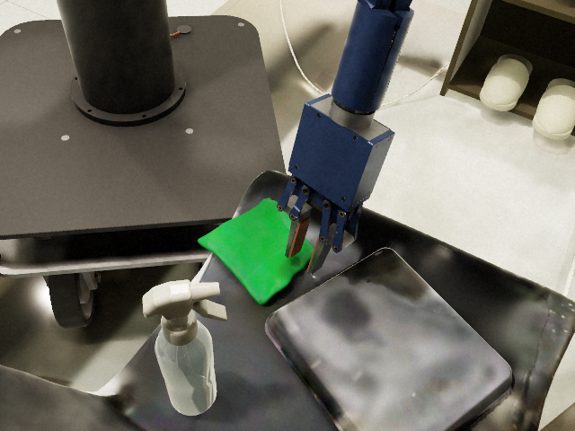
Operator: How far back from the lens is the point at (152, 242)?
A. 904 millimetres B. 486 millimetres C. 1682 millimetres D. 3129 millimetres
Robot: A
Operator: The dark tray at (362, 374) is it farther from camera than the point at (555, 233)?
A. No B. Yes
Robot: A
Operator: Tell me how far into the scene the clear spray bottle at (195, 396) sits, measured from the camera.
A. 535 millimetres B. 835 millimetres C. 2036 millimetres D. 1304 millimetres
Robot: A
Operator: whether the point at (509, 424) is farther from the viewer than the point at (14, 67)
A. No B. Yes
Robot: A
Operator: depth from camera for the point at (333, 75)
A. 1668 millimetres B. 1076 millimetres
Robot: A
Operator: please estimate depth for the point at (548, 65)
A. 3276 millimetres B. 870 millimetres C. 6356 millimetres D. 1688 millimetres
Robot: D
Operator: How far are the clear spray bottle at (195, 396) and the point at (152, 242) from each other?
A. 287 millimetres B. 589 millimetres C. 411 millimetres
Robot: C
